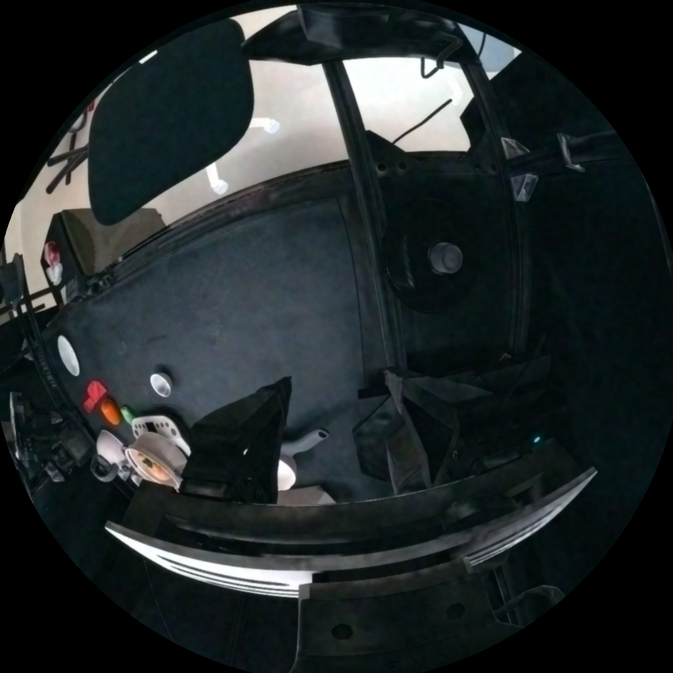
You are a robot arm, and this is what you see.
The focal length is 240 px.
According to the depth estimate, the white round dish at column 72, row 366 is 303 mm from the camera.
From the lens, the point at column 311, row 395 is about 293 mm away.
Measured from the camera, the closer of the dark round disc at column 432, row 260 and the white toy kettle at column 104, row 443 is the dark round disc.
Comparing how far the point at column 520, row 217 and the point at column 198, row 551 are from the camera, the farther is the point at column 520, row 217.
